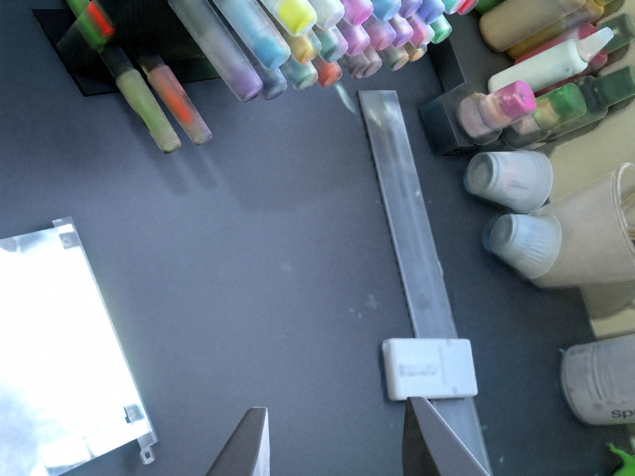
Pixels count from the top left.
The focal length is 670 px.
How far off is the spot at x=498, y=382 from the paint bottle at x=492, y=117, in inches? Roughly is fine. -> 7 in
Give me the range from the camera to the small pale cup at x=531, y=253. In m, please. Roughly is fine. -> 0.49 m
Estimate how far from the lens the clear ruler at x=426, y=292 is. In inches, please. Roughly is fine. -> 17 in
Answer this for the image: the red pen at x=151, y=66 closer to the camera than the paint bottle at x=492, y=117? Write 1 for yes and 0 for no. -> 1
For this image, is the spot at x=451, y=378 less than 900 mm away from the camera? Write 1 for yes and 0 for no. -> 1
